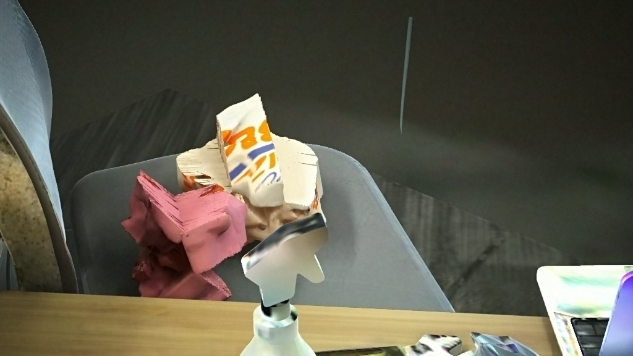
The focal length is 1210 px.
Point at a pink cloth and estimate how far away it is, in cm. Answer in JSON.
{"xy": [164, 262], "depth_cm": 134.4}
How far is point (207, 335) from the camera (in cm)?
110.1
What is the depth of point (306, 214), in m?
1.434
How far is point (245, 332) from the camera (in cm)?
110.6
